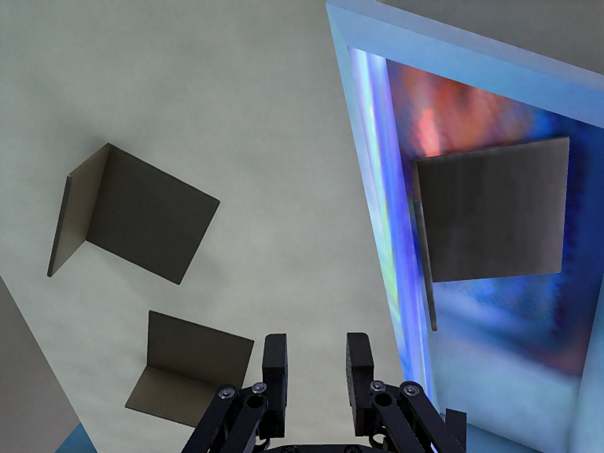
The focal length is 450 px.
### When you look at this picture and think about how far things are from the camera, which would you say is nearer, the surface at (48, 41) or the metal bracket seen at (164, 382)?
surface at (48, 41)

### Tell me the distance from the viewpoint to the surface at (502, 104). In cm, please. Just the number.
19.8

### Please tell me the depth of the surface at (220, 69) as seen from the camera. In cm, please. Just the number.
21.3

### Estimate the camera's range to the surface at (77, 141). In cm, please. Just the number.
25.1

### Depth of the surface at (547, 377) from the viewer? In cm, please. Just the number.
29.2

